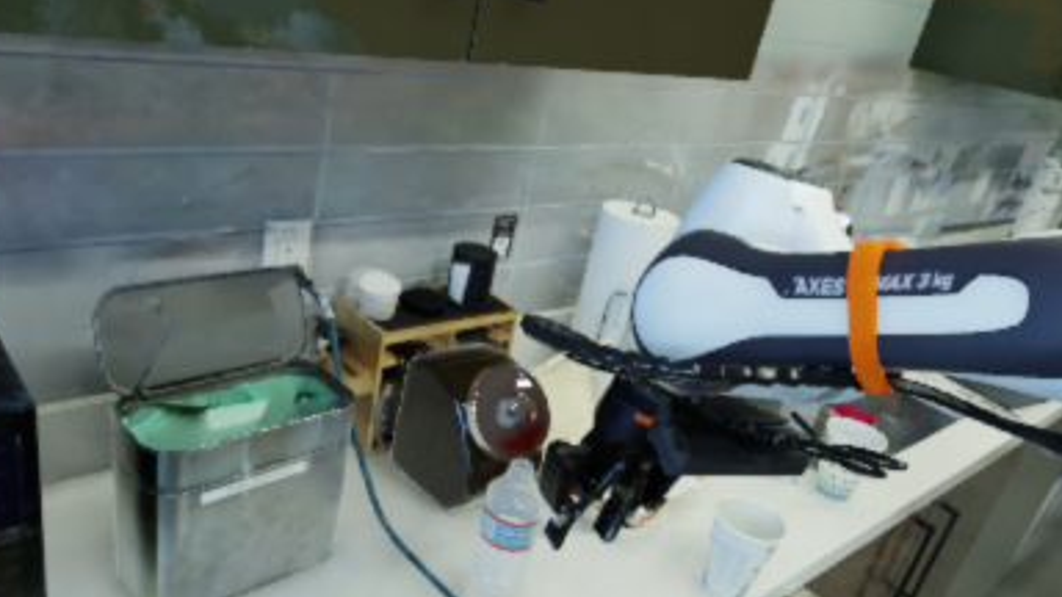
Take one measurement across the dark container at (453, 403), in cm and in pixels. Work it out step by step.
Actual size ≈ 21.9 cm
Opposite edges: (447, 510), (457, 345)
Apparent size = √((457 - 447)² + (510 - 345)²) = 165 px
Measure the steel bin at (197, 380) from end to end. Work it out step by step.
Actual size ≈ 35.4 cm
Opposite edges: (215, 273), (246, 594)
Apparent size = √((246 - 215)² + (594 - 273)²) = 322 px
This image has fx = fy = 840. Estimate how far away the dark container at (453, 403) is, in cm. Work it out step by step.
Distance = focal length · actual size / apparent size = 840 · 21.9 / 165 = 111.5 cm
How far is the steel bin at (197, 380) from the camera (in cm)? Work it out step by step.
Distance = focal length · actual size / apparent size = 840 · 35.4 / 322 = 92.3 cm
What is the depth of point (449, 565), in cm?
103.9
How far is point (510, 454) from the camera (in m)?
1.070
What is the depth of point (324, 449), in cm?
92.3
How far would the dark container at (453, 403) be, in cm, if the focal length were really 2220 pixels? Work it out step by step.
Distance = focal length · actual size / apparent size = 2220 · 21.9 / 165 = 294.7 cm
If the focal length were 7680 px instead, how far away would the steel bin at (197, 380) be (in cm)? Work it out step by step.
Distance = focal length · actual size / apparent size = 7680 · 35.4 / 322 = 844.3 cm
